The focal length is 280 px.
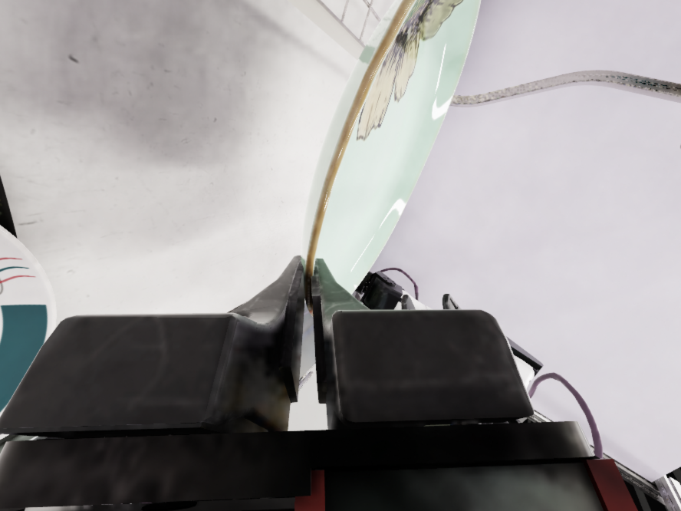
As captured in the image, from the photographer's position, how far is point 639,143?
648mm

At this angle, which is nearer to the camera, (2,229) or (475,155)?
(2,229)

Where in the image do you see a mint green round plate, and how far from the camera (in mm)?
[351,217], 190 mm

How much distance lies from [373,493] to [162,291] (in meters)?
0.299

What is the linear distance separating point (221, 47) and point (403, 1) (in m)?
0.182

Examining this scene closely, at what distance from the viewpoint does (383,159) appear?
7.63 inches

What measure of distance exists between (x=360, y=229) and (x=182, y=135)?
156 mm

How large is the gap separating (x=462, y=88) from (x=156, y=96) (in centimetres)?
80.2

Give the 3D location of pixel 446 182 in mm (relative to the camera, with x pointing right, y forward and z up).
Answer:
(306, 845, 214)

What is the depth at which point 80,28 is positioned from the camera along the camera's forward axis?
139 mm

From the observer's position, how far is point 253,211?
32.9 centimetres

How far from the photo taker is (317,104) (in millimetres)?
338

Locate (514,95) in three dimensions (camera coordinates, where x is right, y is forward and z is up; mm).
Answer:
(201, 343, 187)

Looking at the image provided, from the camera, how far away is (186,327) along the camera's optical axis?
0.032 m

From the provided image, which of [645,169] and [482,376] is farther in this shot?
[645,169]

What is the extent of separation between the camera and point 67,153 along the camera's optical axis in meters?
0.157

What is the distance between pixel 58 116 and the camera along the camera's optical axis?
0.147m

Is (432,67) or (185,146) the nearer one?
(432,67)
